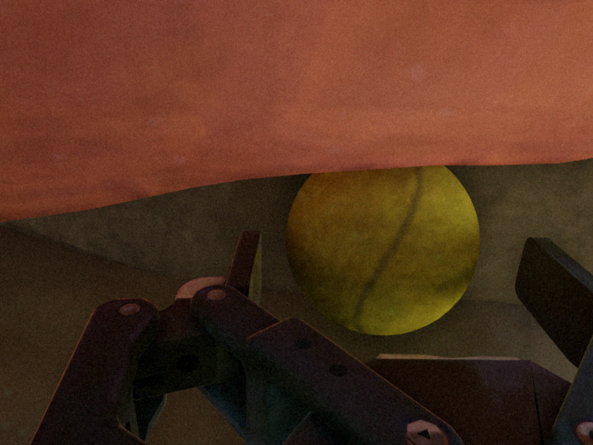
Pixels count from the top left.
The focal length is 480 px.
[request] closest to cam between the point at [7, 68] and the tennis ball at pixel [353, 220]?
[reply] The point at [7, 68]
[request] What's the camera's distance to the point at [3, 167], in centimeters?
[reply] 8.6cm
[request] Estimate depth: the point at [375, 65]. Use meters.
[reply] 0.072m
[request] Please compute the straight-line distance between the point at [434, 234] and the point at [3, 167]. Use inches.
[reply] 4.1in
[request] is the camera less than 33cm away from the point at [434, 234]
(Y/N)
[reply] Y
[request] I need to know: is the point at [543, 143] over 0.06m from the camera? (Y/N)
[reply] Y
